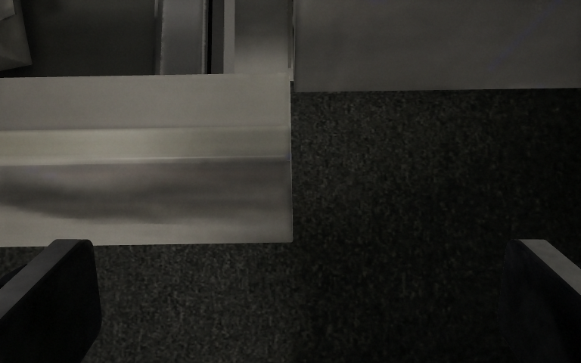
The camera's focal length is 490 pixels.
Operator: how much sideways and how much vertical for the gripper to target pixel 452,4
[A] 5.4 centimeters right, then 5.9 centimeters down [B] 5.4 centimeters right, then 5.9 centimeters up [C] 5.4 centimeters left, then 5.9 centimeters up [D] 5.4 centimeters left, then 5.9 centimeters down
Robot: [B] 5.4 centimeters right, then 5.9 centimeters up
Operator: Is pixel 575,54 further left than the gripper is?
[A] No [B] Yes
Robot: [A] No
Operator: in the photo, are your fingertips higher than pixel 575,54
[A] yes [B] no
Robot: [B] no
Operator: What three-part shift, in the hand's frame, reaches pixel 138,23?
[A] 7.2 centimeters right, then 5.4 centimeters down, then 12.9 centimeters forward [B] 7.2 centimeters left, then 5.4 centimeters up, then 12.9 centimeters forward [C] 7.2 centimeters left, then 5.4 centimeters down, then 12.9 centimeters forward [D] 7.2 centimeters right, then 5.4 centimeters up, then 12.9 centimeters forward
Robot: [B] 7.2 centimeters left, then 5.4 centimeters up, then 12.9 centimeters forward
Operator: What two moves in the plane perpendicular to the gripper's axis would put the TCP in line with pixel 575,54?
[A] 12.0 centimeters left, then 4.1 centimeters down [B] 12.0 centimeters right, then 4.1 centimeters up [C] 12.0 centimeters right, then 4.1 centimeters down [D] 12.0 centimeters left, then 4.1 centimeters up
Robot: [B] 12.0 centimeters right, then 4.1 centimeters up
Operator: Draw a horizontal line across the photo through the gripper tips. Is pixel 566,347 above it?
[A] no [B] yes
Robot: [A] no
